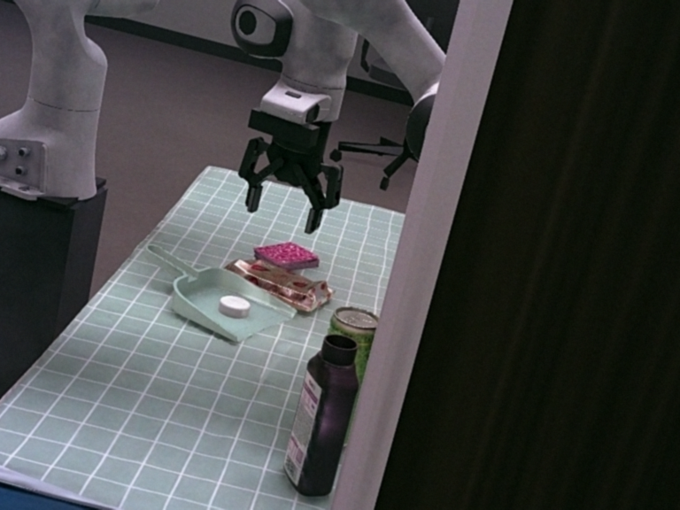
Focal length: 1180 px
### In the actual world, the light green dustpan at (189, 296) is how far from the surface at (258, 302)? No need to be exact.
~0.1 meters

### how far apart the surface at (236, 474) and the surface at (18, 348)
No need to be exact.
~0.8 meters

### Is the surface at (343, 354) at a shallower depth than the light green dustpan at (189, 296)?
Yes

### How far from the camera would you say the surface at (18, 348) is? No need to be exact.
~1.9 meters

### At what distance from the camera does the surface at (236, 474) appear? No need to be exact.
~1.2 meters

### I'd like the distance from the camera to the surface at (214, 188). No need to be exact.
~2.1 meters

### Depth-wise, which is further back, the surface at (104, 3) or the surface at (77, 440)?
The surface at (104, 3)

